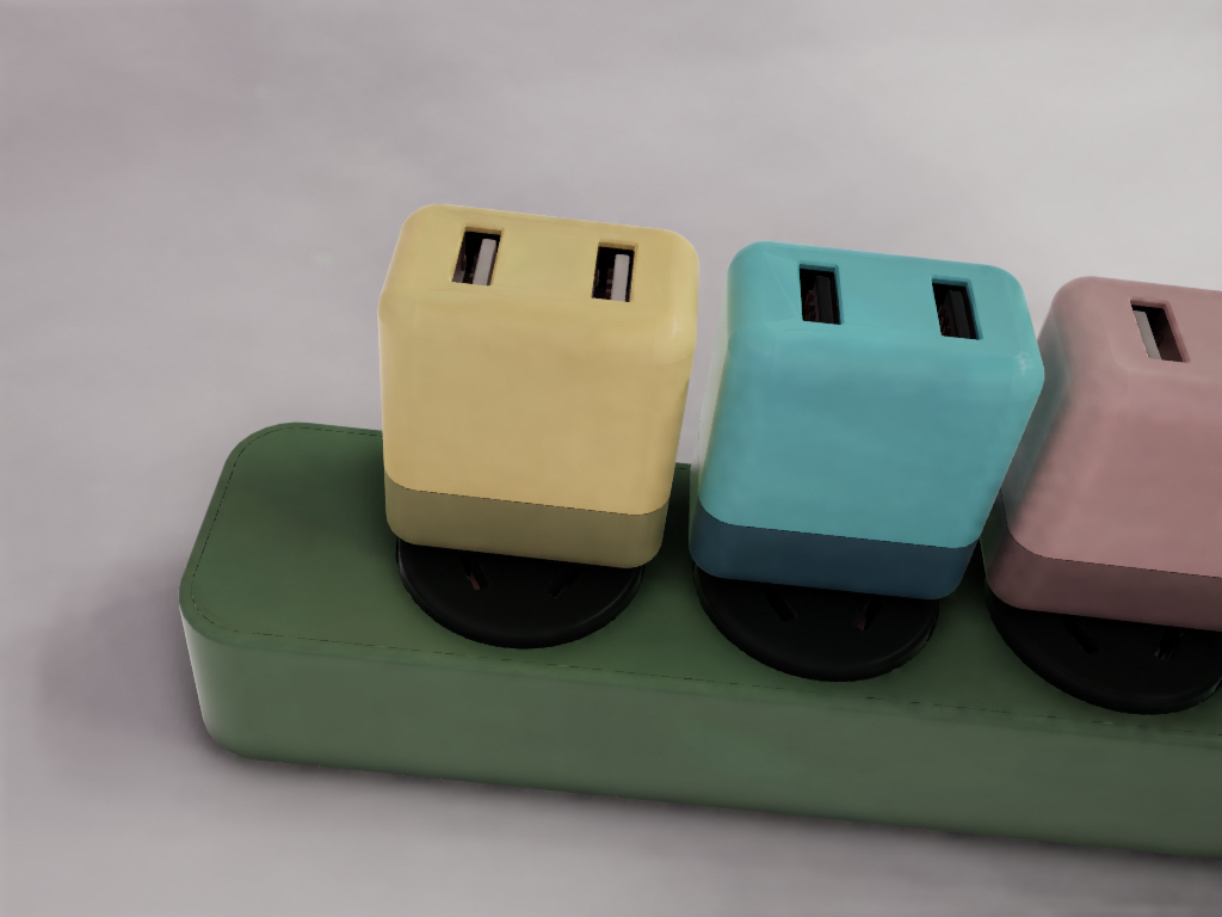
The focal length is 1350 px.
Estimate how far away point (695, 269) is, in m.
0.181
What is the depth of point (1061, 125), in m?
0.371
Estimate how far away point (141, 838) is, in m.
0.198
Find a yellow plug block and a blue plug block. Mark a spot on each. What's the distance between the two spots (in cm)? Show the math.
Yellow plug block: pixel (514, 362), depth ≈ 17.1 cm
Blue plug block: pixel (878, 414), depth ≈ 17.4 cm
Gap across the image ≈ 4.7 cm
Depth gap = 17.4 − 17.1 = 0.3 cm
Total distance = √(gap across the image² + depth gap²) = √(4.7² + 0.3²) = 4.7 cm
